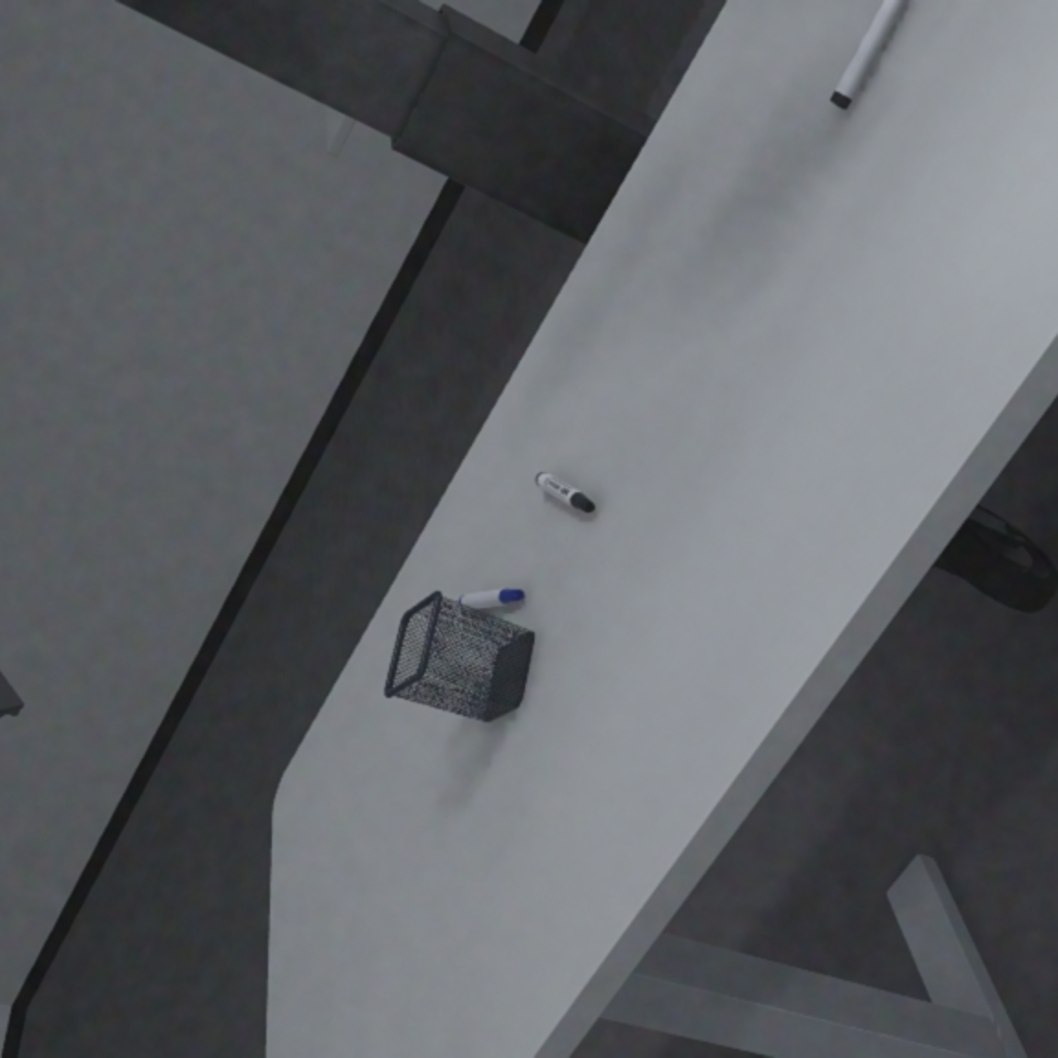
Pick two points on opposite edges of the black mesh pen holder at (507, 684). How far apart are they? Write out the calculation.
Real size ≈ 12.0 cm
Opposite edges: (397, 640), (528, 673)
Apparent size = √((528 - 397)² + (673 - 640)²) = 135 px
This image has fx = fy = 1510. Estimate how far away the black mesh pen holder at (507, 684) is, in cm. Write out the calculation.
Depth = focal length · real size / apparent size = 1510 · 12.0 / 135 = 134.2 cm
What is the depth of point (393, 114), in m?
1.58
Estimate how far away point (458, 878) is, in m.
1.23
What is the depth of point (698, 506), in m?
1.10
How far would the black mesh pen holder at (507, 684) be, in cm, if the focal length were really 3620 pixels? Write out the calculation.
Depth = focal length · real size / apparent size = 3620 · 12.0 / 135 = 321.8 cm
